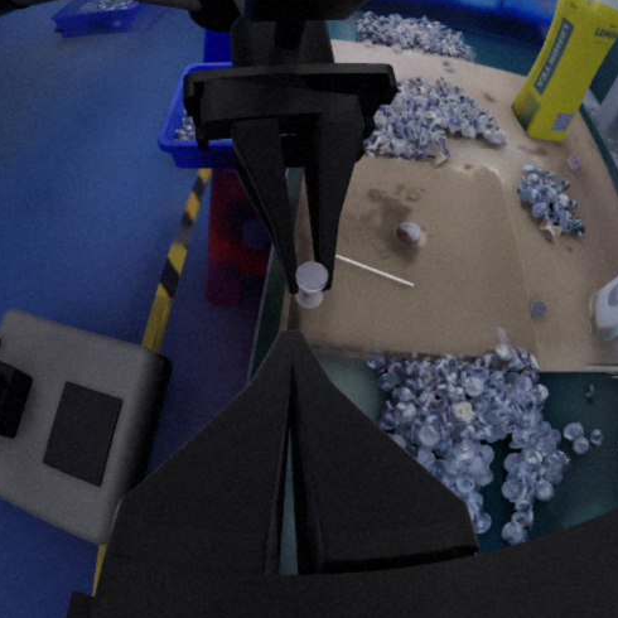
The distance from the camera to the yellow drink bottle located at (564, 68) is 0.288 m.
The 3D distance between the point at (609, 493) and the yellow drink bottle located at (564, 68) comes to 0.389 m.
The estimated depth of the white glue bottle located at (614, 312) from the camera is 0.250 m.
The range from the camera to the point at (191, 396) is 0.987 m.
Depth comparison of the point at (609, 493) and the point at (177, 66): the farther is the point at (177, 66).
The point at (246, 305) is at a depth of 1.102 m.
The range from the camera to the point at (17, 473) is 0.675 m.
